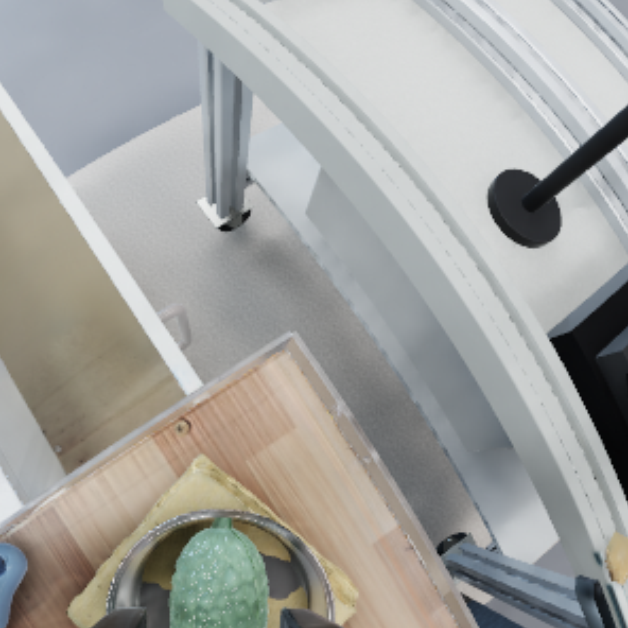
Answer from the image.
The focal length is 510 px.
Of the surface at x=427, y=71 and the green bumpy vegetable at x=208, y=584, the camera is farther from the surface at x=427, y=71.
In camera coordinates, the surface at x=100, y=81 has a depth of 87 centimetres.
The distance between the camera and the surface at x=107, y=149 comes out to 82 centimetres.
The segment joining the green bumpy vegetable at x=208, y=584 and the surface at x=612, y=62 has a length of 61 centimetres.
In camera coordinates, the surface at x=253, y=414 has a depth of 23 centimetres.
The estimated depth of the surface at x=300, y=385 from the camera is 24 centimetres.
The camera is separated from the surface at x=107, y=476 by 21 centimetres.
